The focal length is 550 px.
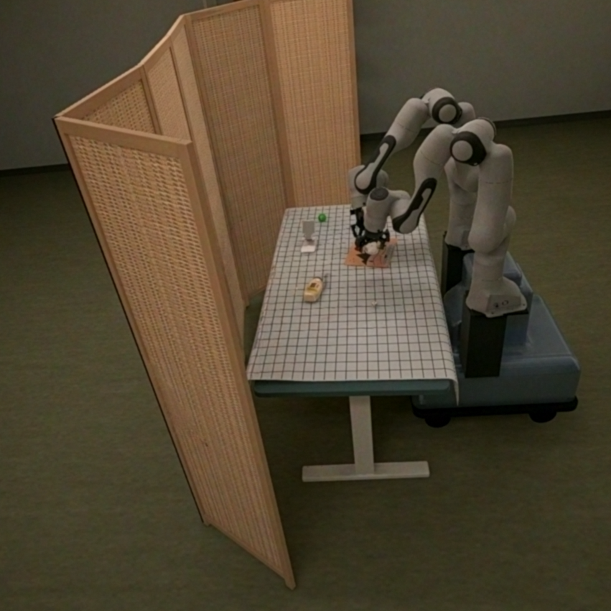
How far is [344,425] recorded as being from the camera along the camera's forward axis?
2.686m

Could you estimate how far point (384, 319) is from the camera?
215.2 cm

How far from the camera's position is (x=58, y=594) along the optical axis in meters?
2.150

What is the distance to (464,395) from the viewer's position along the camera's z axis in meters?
2.427

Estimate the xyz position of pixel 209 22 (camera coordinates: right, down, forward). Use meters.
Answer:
(-0.477, -1.404, 2.707)

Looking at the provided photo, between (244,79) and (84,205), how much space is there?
178.2 centimetres

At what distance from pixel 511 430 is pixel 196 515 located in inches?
58.31

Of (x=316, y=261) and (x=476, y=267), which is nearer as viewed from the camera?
(x=476, y=267)

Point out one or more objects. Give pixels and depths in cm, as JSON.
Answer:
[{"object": "white phone stand", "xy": [310, 226], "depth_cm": 264.0}, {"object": "folding screen", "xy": [217, 168], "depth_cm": 304.4}]

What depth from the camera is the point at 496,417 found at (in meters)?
2.625

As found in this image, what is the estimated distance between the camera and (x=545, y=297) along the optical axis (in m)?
3.331

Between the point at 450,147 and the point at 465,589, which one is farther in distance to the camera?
the point at 465,589

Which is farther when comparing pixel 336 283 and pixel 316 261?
pixel 316 261

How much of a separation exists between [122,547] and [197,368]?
1.171 m

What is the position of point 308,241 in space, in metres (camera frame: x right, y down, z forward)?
(0.014, -0.319, 2.706)

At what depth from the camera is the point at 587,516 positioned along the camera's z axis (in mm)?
2176

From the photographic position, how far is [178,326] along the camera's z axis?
5.019 ft

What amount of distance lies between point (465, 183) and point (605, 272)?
1.729 m
